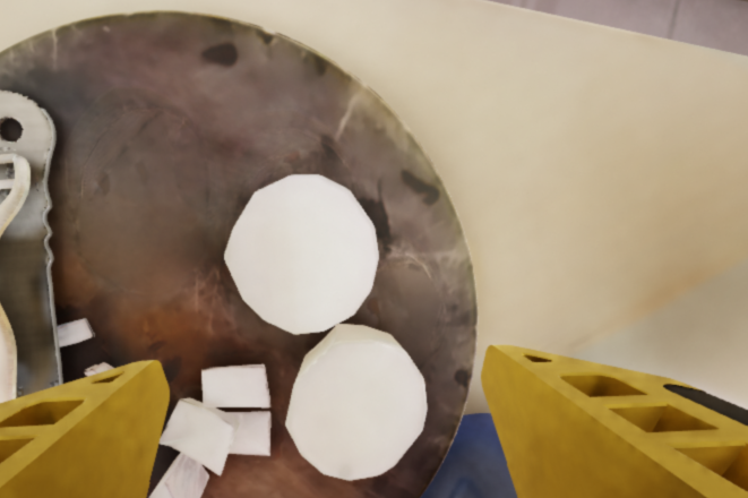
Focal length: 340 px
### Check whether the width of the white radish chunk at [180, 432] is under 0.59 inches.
no

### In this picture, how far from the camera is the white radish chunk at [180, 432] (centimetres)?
about 16.3 centimetres

